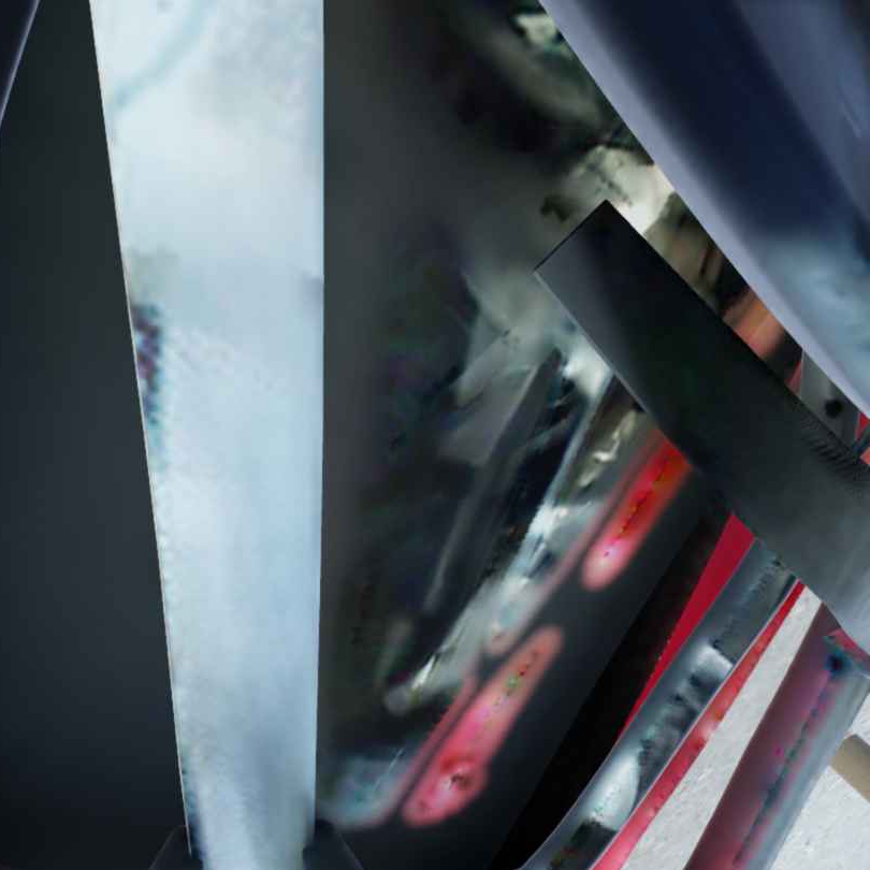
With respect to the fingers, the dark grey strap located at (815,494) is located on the right.
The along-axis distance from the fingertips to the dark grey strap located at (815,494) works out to 87 mm.
